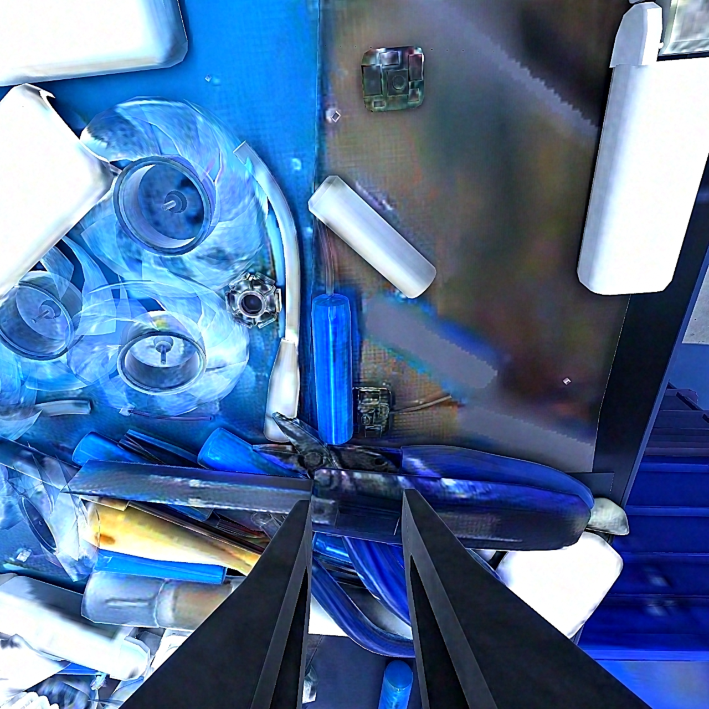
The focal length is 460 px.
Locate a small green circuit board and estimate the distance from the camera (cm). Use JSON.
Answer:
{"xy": [401, 69], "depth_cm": 12.0}

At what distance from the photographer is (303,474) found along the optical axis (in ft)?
0.59

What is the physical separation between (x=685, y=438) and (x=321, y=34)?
898 mm

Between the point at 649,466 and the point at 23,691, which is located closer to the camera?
the point at 23,691

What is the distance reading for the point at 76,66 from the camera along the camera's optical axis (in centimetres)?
11.1

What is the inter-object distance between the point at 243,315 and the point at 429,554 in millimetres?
92

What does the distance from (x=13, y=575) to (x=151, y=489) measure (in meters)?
0.11

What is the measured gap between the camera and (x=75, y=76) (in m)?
0.12

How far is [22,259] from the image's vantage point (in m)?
0.12

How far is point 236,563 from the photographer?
180mm

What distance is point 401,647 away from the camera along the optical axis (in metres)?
0.20

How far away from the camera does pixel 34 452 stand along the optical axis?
0.16 m

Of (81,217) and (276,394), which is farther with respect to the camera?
(276,394)

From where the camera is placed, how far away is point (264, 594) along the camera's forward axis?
0.07 meters

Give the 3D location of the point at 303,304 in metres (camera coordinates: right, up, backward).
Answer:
(-0.017, 0.016, -0.149)

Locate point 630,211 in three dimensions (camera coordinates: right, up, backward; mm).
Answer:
(71, 37, -119)

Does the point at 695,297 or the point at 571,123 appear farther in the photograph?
the point at 695,297

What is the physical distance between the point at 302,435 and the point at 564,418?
9.7cm
